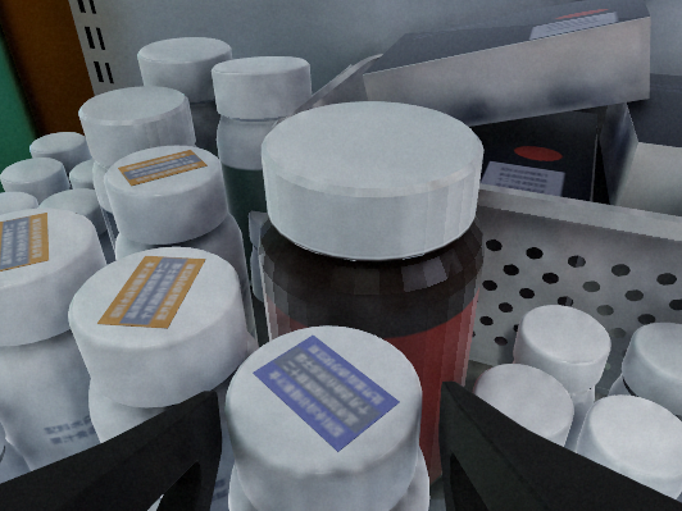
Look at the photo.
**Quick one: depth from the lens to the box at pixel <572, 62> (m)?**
0.204

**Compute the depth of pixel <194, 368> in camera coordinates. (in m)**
0.127

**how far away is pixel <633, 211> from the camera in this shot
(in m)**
0.166

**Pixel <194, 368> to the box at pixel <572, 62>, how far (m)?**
0.171

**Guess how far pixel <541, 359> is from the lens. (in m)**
0.169

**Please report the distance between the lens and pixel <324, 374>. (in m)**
0.114

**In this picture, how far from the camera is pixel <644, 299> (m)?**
0.188

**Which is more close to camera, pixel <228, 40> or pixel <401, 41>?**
pixel <401, 41>

